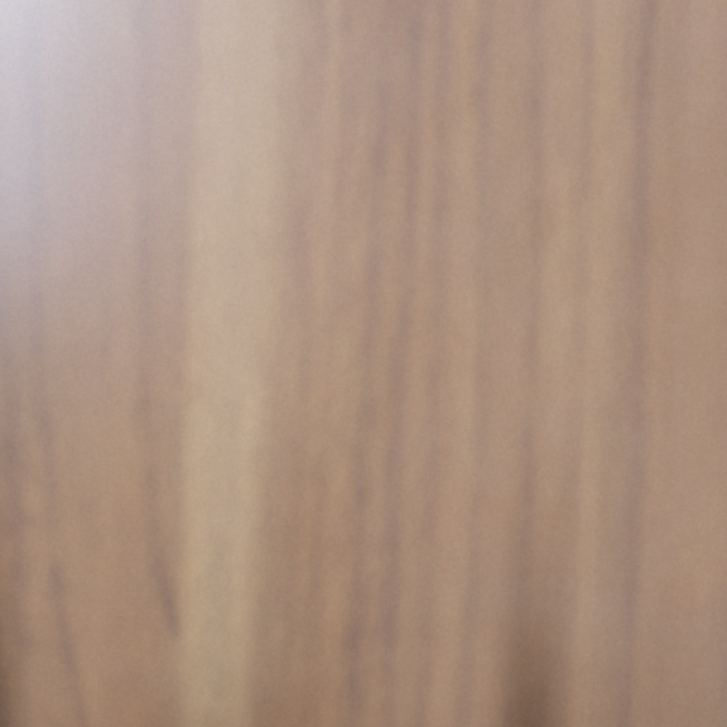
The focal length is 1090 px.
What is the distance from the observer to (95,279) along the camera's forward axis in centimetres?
15.6

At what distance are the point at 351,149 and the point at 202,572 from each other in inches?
2.66

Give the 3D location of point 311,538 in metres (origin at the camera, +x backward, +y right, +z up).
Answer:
(-0.167, -0.008, -0.027)

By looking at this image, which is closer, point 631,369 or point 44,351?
point 44,351

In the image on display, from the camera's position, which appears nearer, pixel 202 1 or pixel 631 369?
pixel 202 1

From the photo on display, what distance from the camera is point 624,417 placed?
0.587ft

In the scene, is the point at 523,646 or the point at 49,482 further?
the point at 523,646

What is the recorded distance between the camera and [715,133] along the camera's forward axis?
179mm

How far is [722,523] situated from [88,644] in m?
0.11

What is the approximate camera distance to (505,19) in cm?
16.9

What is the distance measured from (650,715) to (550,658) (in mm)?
22

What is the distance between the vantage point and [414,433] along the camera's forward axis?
0.17 m

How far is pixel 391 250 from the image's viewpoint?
0.17m

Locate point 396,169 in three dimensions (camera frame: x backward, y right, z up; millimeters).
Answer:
(-166, 5, 29)

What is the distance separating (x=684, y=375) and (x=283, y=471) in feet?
0.23

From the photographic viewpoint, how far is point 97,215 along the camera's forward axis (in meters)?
0.15

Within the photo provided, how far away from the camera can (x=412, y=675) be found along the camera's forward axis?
0.17 metres

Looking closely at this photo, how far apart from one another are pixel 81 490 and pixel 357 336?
47 millimetres

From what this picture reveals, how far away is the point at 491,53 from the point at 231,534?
0.273ft

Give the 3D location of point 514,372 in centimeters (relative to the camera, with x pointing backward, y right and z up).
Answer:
(-17.3, 2.4, -0.2)

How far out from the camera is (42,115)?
152mm
